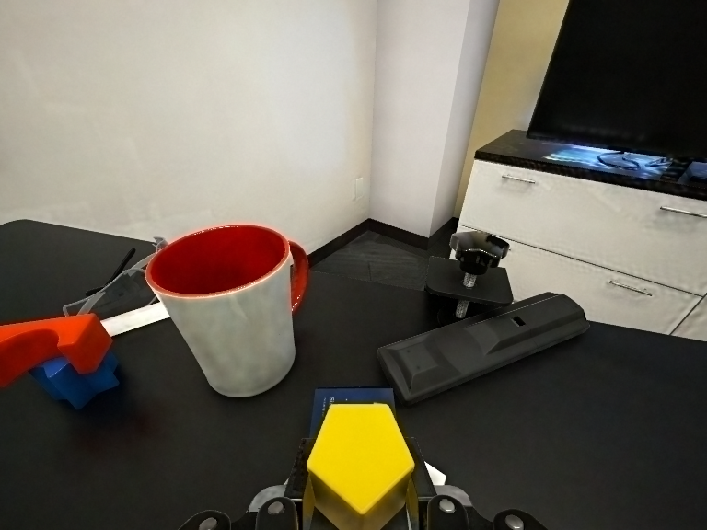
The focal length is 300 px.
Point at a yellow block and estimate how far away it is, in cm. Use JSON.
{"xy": [377, 459], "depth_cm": 11.2}
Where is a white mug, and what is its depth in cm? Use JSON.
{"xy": [214, 278], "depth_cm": 24.4}
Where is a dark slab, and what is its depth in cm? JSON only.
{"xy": [457, 360], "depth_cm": 24.0}
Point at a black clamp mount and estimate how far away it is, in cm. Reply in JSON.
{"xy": [477, 259], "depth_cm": 24.2}
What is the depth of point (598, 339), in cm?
28.1
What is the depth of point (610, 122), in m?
1.105
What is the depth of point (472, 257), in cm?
24.2
